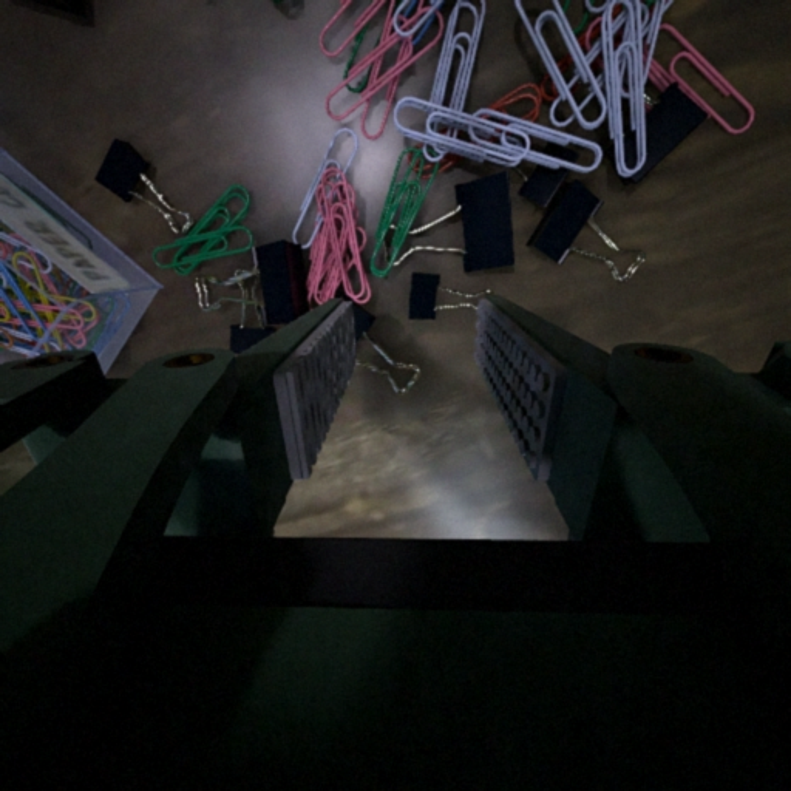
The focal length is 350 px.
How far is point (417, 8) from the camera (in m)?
0.12
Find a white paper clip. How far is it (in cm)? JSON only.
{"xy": [641, 101], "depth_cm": 11.3}
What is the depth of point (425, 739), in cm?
1.5
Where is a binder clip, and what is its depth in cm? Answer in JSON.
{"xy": [417, 294], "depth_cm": 15.0}
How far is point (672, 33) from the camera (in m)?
0.12
